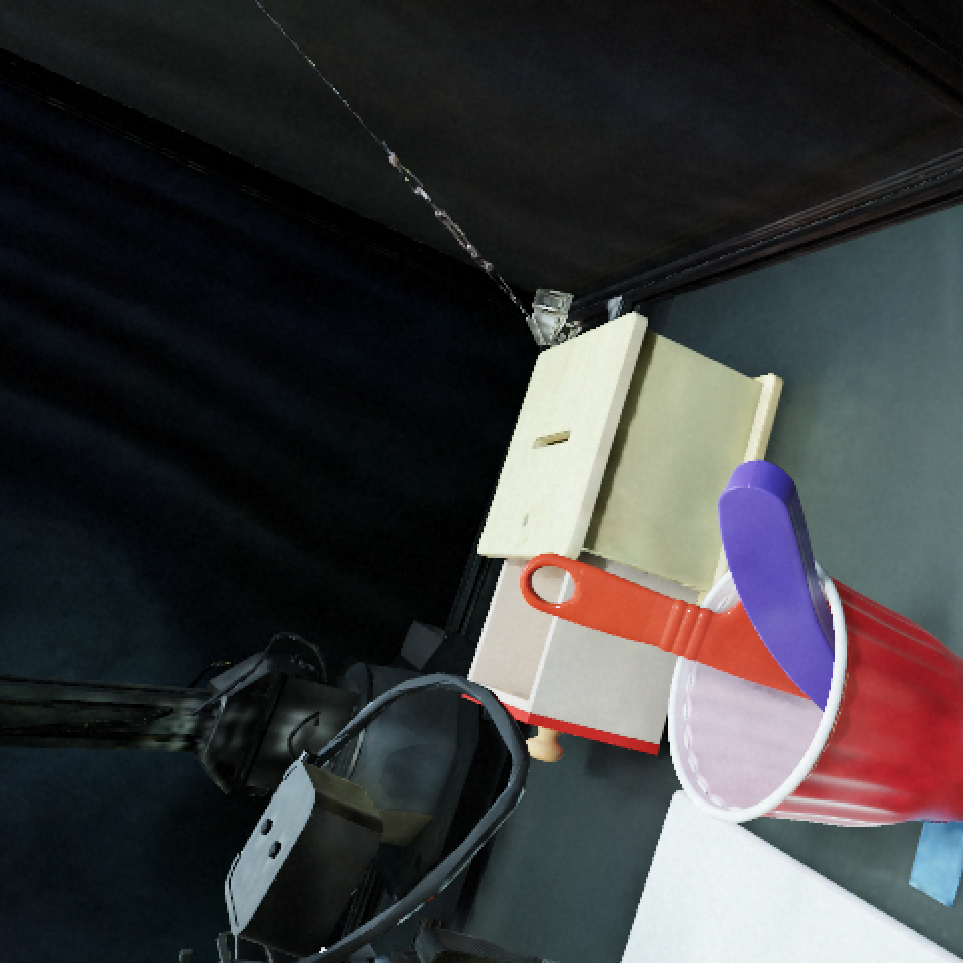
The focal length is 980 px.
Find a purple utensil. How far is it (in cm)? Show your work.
Location: (785, 626)
Opposite edges: (740, 599), (818, 577)
Size in the image = √((818 − 740)² + (599 − 577)²) = 81 px
True size ≈ 2.8 cm
Distance = focal length × true size ÷ size in the image = 980 × 2.8 ÷ 81 = 33.9 cm
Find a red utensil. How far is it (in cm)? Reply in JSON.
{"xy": [703, 638], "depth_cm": 39.0}
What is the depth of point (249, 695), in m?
0.712
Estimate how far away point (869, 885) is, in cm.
41.7
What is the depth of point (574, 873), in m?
0.629
